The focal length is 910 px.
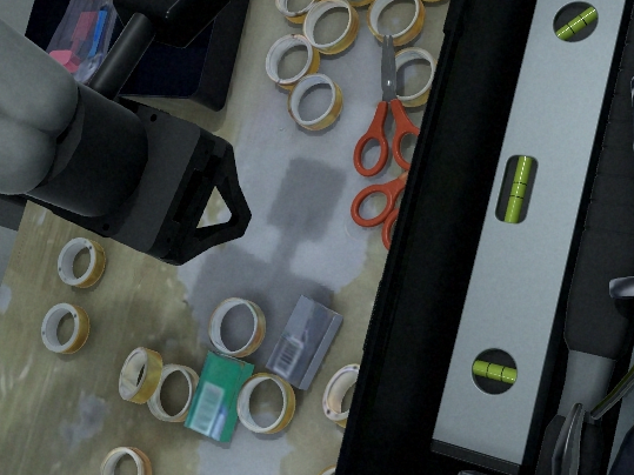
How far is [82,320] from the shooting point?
0.647 m

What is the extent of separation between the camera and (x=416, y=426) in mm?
507

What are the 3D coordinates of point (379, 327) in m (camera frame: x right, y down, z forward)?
(0.031, 0.045, 0.456)

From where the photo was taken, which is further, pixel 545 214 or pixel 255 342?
pixel 255 342

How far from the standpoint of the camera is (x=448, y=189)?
19.45 inches

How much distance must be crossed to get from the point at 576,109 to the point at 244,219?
19.3 cm

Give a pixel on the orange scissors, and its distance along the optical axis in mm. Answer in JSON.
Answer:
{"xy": [387, 213], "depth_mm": 559}

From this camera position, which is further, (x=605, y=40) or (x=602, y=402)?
(x=605, y=40)

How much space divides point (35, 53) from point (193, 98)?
22.7 centimetres

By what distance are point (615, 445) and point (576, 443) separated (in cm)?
1.9

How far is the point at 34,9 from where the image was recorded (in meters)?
0.705

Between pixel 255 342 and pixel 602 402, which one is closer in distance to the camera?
pixel 602 402

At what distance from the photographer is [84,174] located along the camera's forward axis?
15.89 inches

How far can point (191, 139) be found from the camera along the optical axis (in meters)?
0.423

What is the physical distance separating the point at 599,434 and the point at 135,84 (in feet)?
1.363

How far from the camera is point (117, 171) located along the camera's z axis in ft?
1.369

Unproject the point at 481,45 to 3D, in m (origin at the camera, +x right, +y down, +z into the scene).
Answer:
(0.090, -0.105, 0.498)

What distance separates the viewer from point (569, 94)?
1.644 ft
